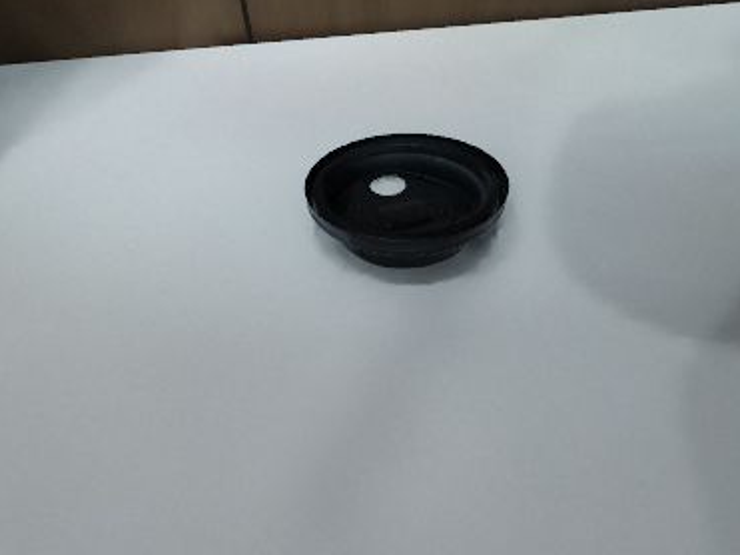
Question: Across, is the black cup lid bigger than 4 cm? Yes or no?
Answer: yes

